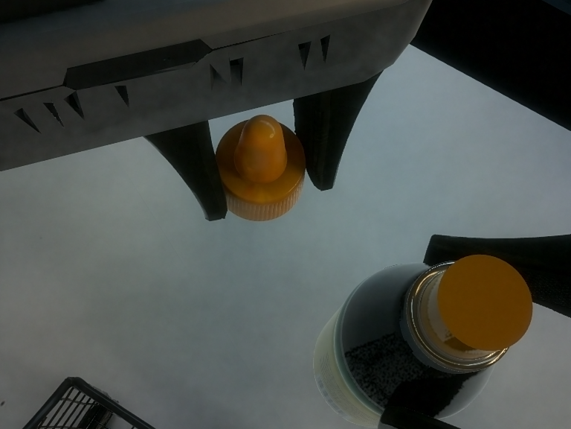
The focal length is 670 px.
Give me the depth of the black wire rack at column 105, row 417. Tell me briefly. Around 37 cm.
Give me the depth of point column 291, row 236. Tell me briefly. Around 42 cm.
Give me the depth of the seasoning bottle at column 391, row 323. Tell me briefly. Around 20 cm.
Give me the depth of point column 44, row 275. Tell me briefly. Around 40 cm.
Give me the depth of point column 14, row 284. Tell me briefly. Around 40 cm.
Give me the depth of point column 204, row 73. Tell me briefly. Around 9 cm.
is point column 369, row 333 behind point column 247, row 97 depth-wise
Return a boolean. True
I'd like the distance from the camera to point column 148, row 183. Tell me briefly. 43 cm from the camera.
